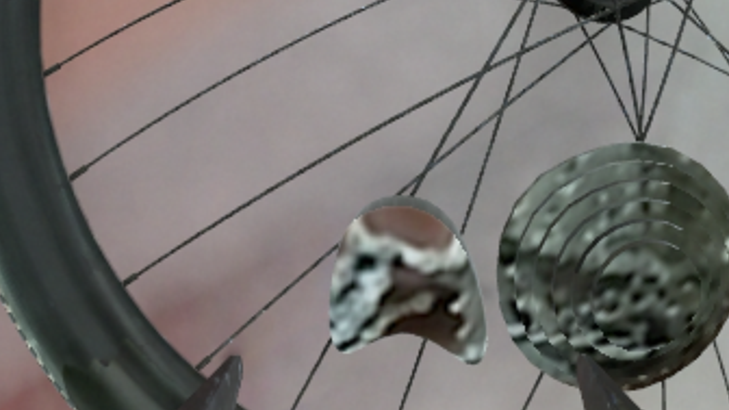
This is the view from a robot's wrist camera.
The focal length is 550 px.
Which of the two, the dark grey gear cassette @ (589, 222) or the spot at pixel (678, 359), is closer to the fingers of the gripper? -> The dark grey gear cassette @ (589, 222)
how much further forward from the jaw tips to the spot at pixel (523, 328) -> 0.067 m
how much left or right till im lined up with the spot at pixel (523, 328) -> Right 0.049 m
